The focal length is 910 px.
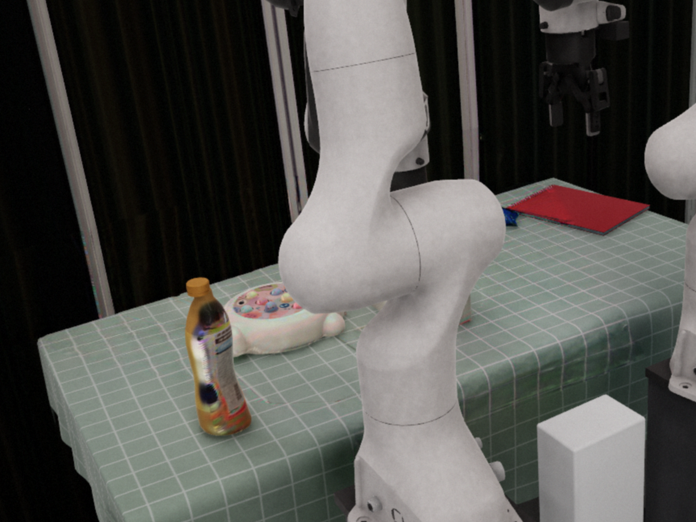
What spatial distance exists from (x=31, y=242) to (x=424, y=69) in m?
0.95

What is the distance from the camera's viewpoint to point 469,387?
1.35 metres

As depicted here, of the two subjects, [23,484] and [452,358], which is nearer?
[452,358]

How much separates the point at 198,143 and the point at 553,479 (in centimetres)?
105.1

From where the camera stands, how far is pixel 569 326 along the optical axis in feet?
4.80

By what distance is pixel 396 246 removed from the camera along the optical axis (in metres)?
0.91

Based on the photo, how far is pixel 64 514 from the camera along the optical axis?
193.4 cm

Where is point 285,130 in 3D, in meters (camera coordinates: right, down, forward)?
(-0.133, -0.279, 1.936)

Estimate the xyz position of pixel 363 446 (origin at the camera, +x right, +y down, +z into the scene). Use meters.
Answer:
(0.018, 0.214, 1.050)

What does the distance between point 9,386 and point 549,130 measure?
1.36 m

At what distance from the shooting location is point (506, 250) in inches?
69.74

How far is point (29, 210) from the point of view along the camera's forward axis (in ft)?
5.70

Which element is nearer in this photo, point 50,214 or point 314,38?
point 314,38

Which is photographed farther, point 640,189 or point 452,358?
point 640,189

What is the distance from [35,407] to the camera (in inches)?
72.10

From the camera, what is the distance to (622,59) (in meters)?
2.17

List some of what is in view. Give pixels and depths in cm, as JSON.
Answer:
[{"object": "orange drink bottle", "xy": [219, 388], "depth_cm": 125.9}, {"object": "red spiral notebook", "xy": [591, 207], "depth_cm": 191.3}]

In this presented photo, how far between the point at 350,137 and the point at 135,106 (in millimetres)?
1019
